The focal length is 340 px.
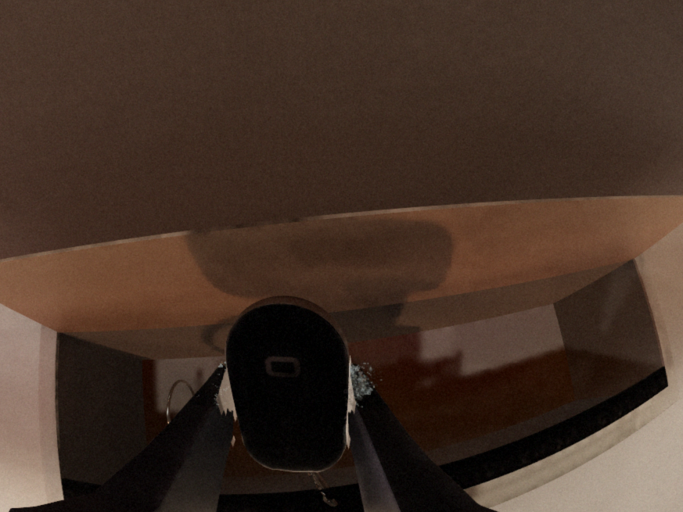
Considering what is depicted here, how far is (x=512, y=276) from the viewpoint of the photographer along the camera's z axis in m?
0.157

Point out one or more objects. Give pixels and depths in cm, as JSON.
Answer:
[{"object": "cable hatch lid", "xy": [545, 243], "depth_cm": 12.5}]

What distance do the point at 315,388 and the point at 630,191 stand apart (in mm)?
222

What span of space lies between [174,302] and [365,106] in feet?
0.317

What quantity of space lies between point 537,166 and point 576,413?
196 mm

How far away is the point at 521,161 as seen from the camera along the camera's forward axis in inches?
4.93

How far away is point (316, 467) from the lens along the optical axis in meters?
0.102

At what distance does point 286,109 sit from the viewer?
8.7 centimetres

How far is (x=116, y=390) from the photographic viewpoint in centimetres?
18.8

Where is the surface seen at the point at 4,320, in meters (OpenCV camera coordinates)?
(-0.204, 0.040, 0.134)

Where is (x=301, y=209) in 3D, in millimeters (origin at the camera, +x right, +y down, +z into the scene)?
(-16, -19, 137)

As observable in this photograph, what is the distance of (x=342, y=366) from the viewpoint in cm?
9.0

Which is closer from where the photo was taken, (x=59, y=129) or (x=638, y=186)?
(x=59, y=129)

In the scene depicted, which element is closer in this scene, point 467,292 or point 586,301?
point 467,292

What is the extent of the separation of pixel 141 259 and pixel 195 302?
3.9 centimetres

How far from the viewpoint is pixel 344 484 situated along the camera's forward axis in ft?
0.573

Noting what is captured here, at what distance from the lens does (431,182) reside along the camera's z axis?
5.22 inches

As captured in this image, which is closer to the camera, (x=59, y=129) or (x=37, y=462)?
(x=59, y=129)
